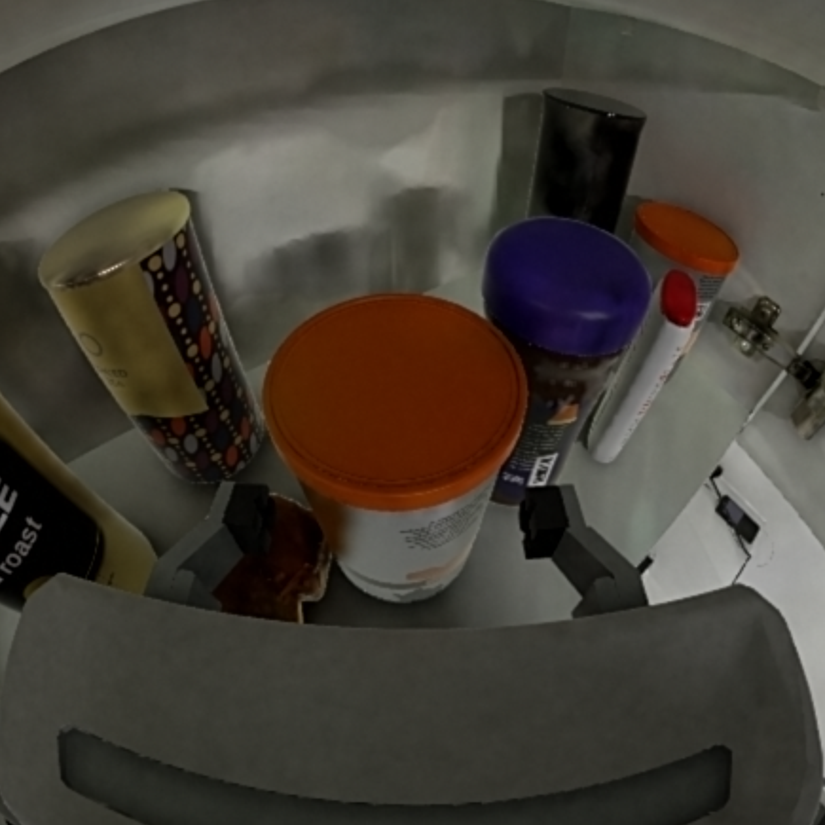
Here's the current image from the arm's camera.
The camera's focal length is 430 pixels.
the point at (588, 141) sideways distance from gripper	Right: 10.9 centimeters.
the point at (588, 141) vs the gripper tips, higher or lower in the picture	Higher.
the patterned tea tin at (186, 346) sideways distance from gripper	Left: 9.5 centimeters.
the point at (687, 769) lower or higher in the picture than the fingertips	Lower.
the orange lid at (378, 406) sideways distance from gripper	Left: 0.4 centimeters.
